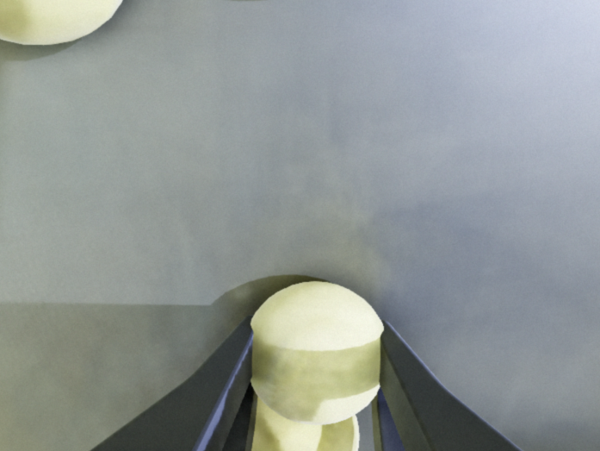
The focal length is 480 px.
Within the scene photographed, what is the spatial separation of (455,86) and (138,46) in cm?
6.0

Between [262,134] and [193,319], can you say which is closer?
[262,134]

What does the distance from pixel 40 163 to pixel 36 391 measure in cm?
7.4

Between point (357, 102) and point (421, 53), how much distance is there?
0.014 m

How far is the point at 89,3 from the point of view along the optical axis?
6.8 cm

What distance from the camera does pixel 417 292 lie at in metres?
0.114

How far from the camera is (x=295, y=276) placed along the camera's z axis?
0.113m

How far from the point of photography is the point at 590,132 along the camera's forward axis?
93 mm

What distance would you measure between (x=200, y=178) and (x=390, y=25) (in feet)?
0.158

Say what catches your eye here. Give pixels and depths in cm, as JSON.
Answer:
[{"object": "yellow dough ball", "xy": [310, 380], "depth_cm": 9.4}]

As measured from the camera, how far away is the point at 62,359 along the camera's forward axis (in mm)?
130

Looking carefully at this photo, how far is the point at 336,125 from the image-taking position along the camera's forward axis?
0.094 m

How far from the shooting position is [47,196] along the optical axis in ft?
0.343

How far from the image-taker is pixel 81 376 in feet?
0.436

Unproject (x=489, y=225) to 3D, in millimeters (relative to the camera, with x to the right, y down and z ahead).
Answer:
(41, 0, 104)

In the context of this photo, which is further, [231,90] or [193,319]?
[193,319]

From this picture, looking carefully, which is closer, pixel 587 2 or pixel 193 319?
pixel 587 2

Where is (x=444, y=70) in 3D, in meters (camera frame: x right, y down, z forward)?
(0.027, -0.029, 0.088)
